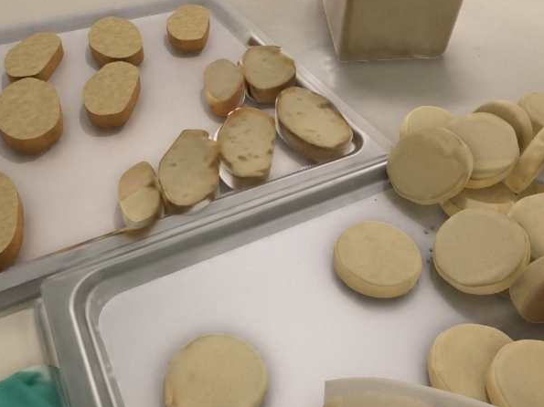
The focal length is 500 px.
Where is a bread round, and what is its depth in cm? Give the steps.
Position in the image: (493, 262)
Edge pixels: (450, 284), (509, 217)
Apparent size = √((509 - 450)² + (284 - 217)²) = 89 px
Real size ≈ 5.2 cm
Distance from the camera = focal length × real size / apparent size = 500 × 5.2 / 89 = 29.2 cm
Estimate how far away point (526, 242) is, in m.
0.28
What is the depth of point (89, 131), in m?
0.41
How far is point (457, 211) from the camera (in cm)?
33.5
